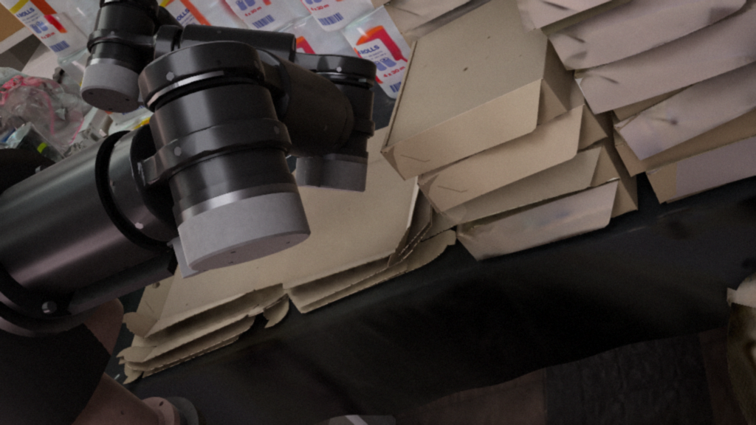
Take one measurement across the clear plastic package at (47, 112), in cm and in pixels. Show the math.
Actual size: about 17.2 cm
Endpoints: (3, 86), (76, 129)
Size in the image = sqrt((76 - 3)^2 + (129 - 86)^2) = 85 px
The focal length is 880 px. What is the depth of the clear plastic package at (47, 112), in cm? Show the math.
Distance = focal length * actual size / size in the image = 880 * 17.2 / 85 = 178.1 cm
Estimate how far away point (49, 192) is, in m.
0.680
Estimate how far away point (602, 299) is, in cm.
121.7
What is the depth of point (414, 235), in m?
1.337
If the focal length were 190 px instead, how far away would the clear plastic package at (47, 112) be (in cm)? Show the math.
Distance = focal length * actual size / size in the image = 190 * 17.2 / 85 = 38.4 cm
